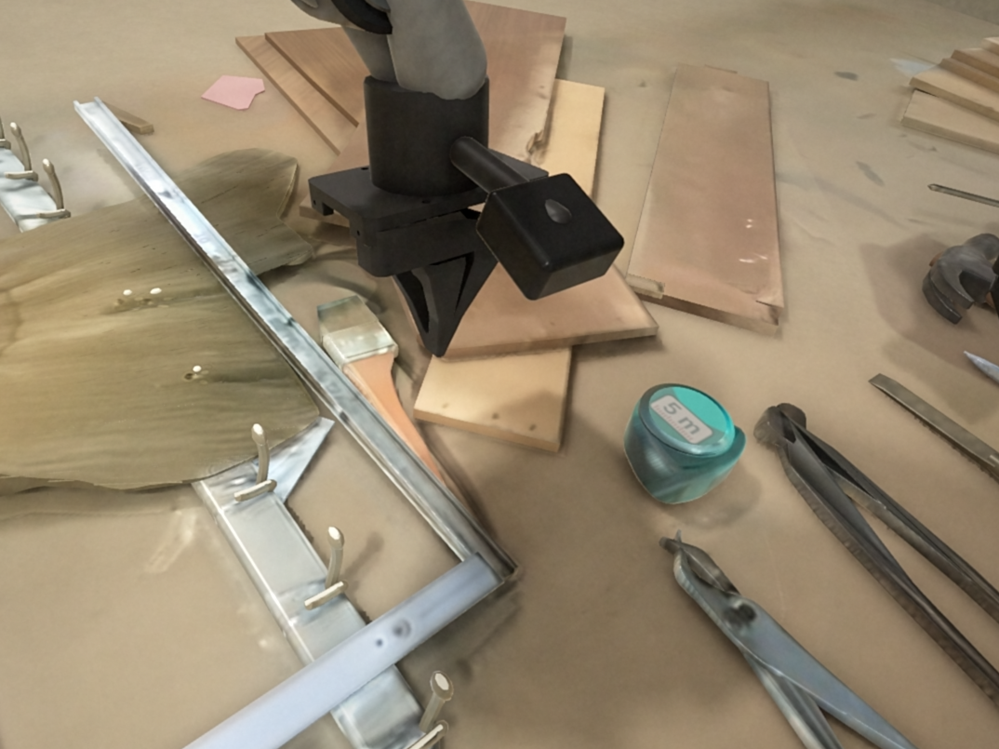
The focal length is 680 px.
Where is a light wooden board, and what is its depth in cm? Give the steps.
Pixel: (526, 388)
Endpoints: (423, 380), (565, 398)
Size in the image = √((565 - 423)² + (398 - 380)²) = 143 px
Actual size ≈ 9.1 cm
Distance from the camera = focal length × actual size / size in the image = 680 × 9.1 / 143 = 43.3 cm
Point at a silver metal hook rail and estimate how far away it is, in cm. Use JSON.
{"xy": [318, 622], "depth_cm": 30.9}
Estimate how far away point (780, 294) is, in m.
0.54
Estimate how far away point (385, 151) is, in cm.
30.1
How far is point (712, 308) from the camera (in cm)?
52.0
